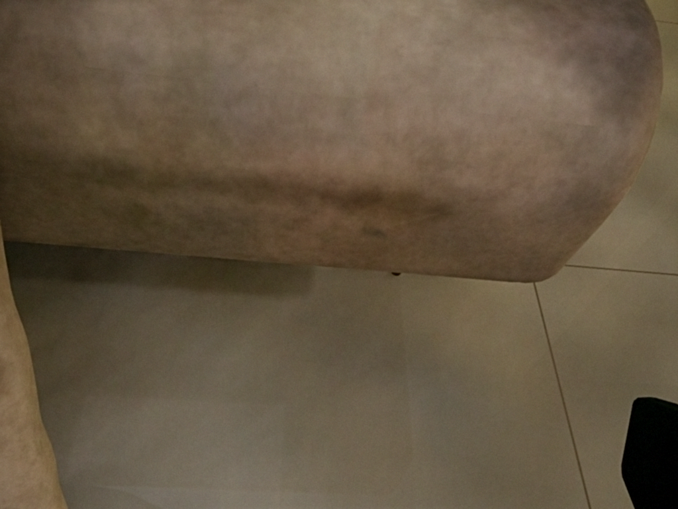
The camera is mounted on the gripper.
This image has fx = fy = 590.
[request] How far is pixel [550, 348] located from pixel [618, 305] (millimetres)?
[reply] 116 mm
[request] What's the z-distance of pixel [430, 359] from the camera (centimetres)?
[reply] 60 cm
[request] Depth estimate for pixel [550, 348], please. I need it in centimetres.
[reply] 63 cm
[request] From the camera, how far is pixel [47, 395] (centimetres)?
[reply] 52 cm
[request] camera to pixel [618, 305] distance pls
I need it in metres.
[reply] 0.68 m
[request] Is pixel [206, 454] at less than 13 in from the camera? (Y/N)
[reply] N
